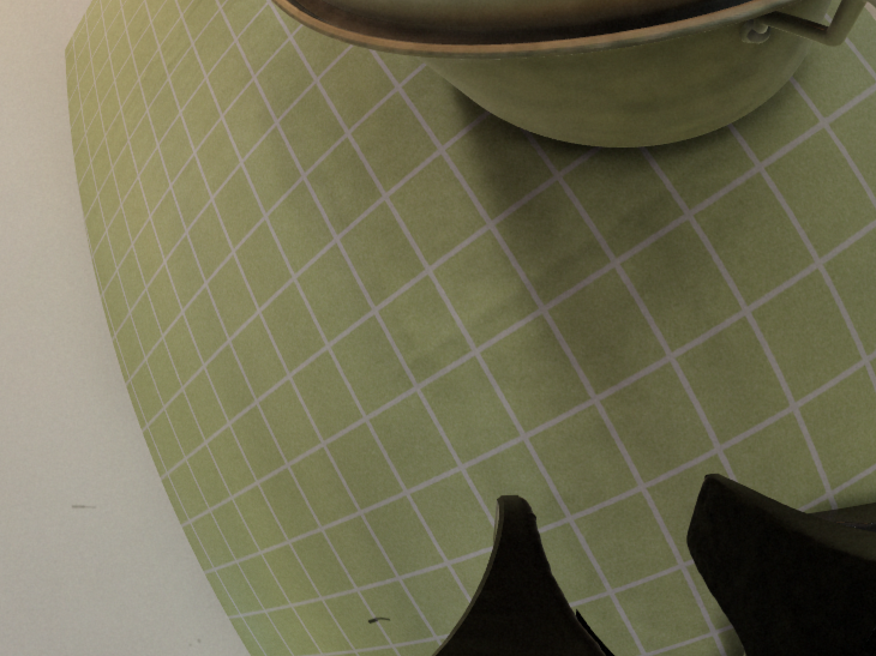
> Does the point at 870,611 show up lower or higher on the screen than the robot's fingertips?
lower
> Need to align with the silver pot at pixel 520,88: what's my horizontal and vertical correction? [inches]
0.7 inches to the left / 4.4 inches up
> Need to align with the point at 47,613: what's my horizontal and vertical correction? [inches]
13.2 inches to the left / 7.6 inches down
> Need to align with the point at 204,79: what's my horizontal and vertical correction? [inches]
8.6 inches to the left / 7.3 inches up
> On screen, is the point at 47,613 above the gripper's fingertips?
no
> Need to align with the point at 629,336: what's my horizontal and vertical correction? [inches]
1.7 inches to the right / 0.8 inches up
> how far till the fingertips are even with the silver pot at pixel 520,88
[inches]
roughly 2.1 inches
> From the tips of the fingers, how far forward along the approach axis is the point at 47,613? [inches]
roughly 4.0 inches
